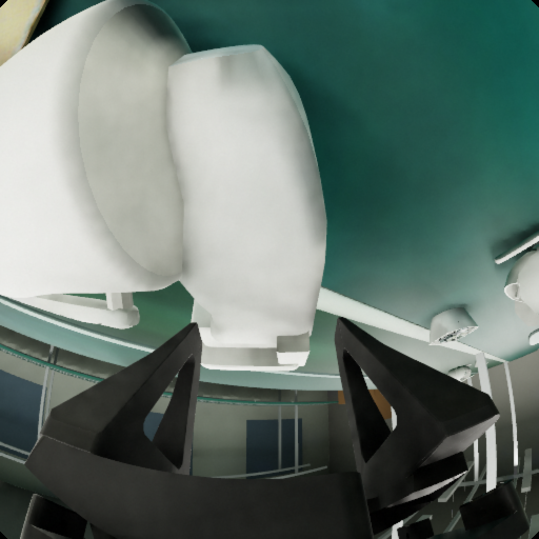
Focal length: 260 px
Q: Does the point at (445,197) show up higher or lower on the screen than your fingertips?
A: higher
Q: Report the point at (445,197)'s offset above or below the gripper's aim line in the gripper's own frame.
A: 5.2 cm up
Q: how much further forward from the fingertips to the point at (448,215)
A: ~7.2 cm
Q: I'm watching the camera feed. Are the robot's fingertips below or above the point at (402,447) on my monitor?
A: above
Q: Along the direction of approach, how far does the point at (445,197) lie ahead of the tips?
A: ~6.4 cm
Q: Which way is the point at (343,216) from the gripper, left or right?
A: right
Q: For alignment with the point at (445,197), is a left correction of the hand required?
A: no
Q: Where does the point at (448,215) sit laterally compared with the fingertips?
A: 14.0 cm right
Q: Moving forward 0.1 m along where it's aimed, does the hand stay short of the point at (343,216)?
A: no
